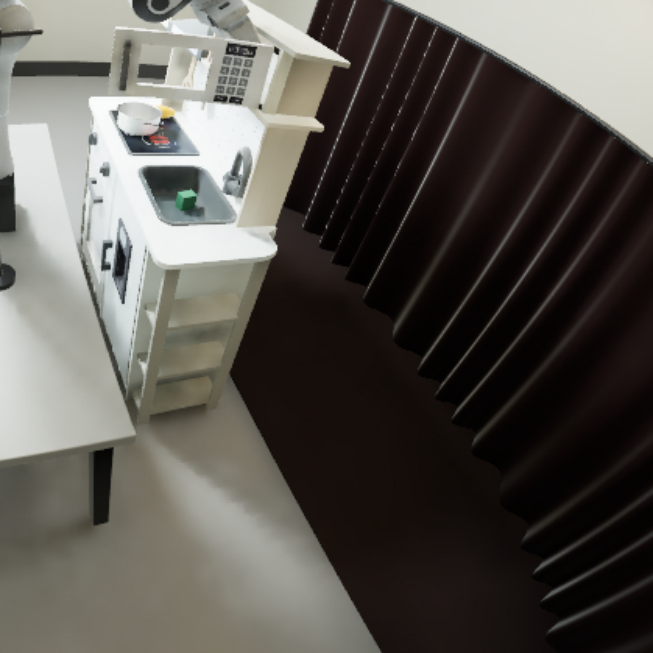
What's the spatial distance between pixel 84,120 and the silver pot at 131,112, in meters? Round it. Just the number.

1.4

Pixel 434,540 is less than 2.1 m from camera, true? Reply YES or NO.

YES

Estimate, in the real 3D scene, the distance from the cabinet door at 117,301 to pixel 602,490. (Unit: meters) Round it. Just the number.

1.3

closer to camera: the cabinet door at 117,301 or pixel 343,92?

cabinet door at 117,301

Work out how far pixel 541,396 is from the camera's viewpoint. (Unit: meters) Round it. Just the number.

1.4

Depth estimate for the silver pot at 131,112, please. (Unit: meters) Round it. Just the number.

1.2

what depth is pixel 616,36 at
(Unit: meters) Round it. Just the number.

1.4

